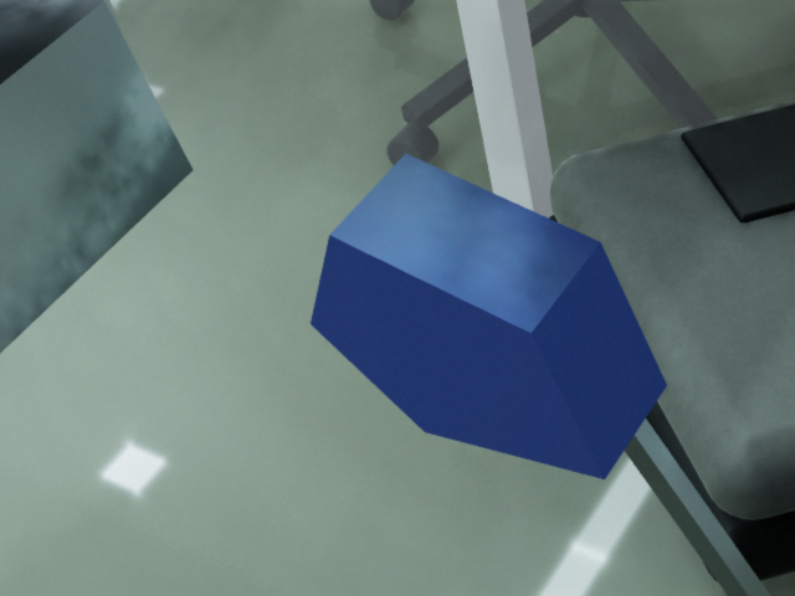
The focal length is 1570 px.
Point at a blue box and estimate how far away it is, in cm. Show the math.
Location: (495, 359)
Endpoints: (325, 251), (656, 402)
Span in pixels = √((656 − 325)² + (402 − 251)²) = 364 px
Real span ≈ 15.4 cm
Distance = focal length × real span / span in pixels = 1570 × 15.4 / 364 = 66.4 cm
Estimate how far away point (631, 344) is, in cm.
65.9
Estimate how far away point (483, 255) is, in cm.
63.8
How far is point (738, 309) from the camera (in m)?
1.402
